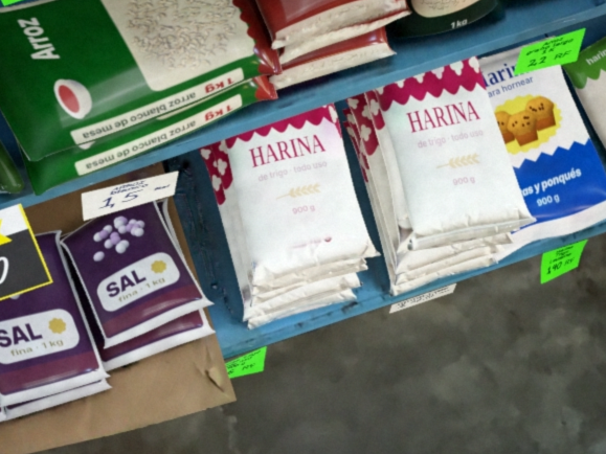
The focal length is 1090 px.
* **the salt bag at column 130, row 293 distance from lens:** 126 cm
* **more distant of the surface at column 197, row 348 / the surface at column 66, row 18:** The surface at column 197, row 348
* **sensor-to-surface at column 484, row 282 distance:** 157 cm
* **the surface at column 501, row 116 camera depth:** 140 cm
